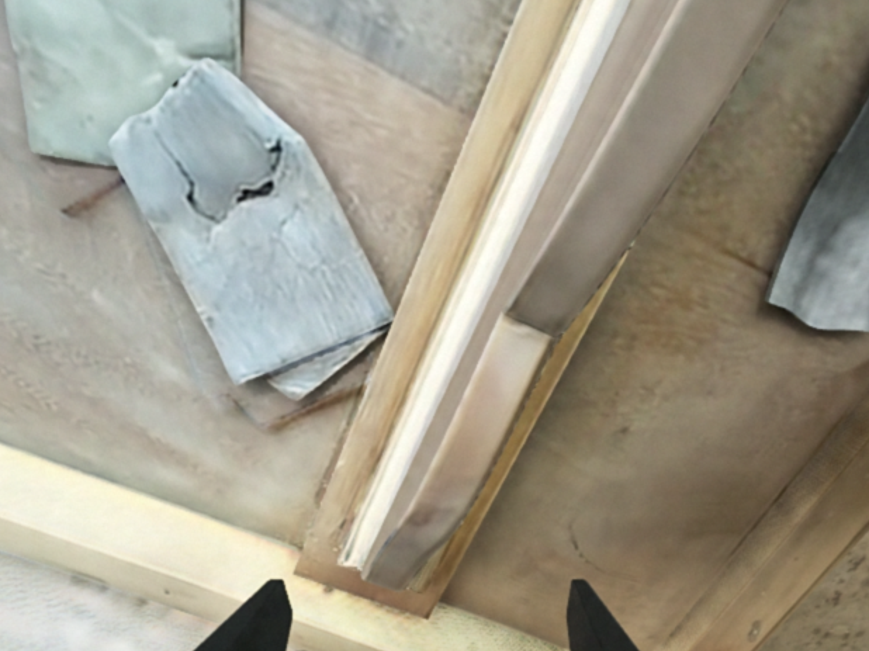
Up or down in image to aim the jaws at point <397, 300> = Up.
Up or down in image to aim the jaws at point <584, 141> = Up.
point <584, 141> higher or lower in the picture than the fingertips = Higher.
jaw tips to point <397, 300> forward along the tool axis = 12 cm.
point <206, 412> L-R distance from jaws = Left by 11 cm.
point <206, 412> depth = 22 cm.
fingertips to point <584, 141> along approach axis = 5 cm.
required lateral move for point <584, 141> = Right.
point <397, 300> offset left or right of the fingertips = Left by 2 cm.
